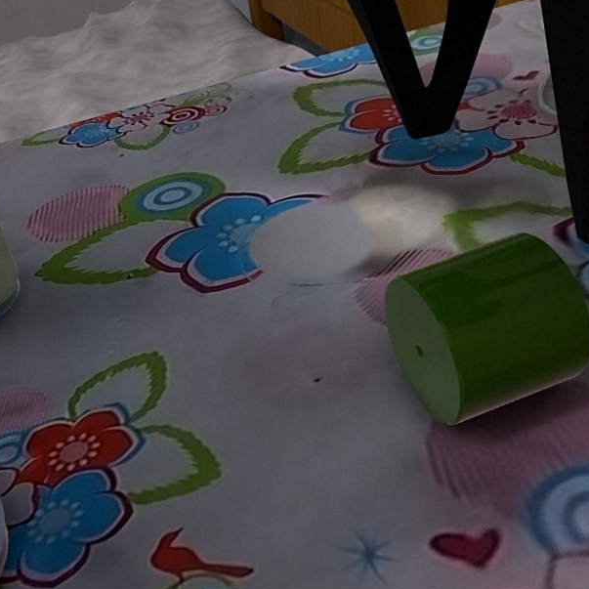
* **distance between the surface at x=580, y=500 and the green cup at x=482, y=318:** 2.4 in
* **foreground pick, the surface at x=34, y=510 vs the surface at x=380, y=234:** The surface at x=34, y=510
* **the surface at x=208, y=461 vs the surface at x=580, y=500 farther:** The surface at x=208, y=461
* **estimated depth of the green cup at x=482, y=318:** 8.2 in
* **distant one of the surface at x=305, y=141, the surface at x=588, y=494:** The surface at x=305, y=141
